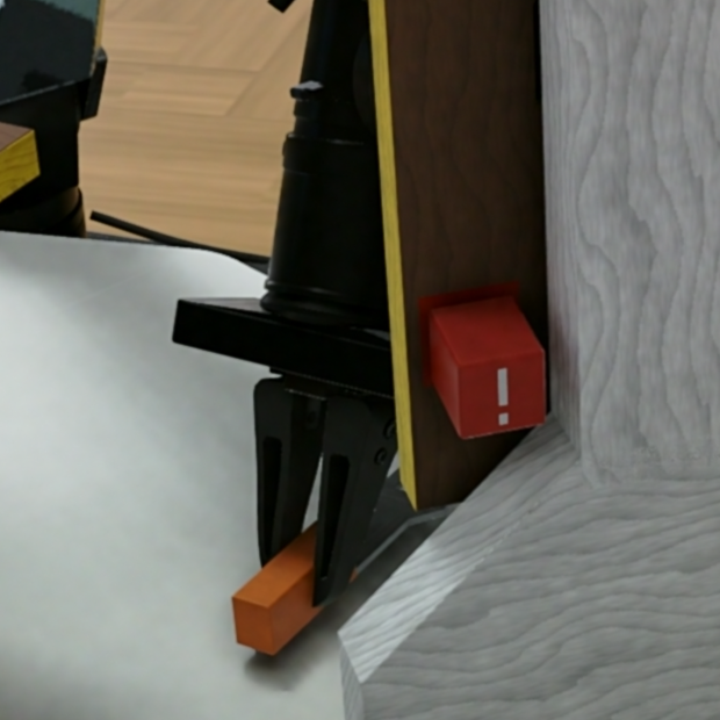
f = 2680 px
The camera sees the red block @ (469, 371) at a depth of 64.4 cm.
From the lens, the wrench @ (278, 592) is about 88.7 cm away.
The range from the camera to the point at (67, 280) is 114.2 cm.
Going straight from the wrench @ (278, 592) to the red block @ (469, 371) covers 26.0 cm.
